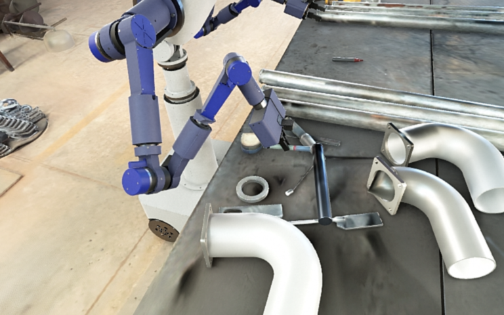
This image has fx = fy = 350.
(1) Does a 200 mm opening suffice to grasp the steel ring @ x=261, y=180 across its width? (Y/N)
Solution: Y.
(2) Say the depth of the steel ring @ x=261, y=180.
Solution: Approx. 971 mm.
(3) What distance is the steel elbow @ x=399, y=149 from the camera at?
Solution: Approx. 1009 mm.
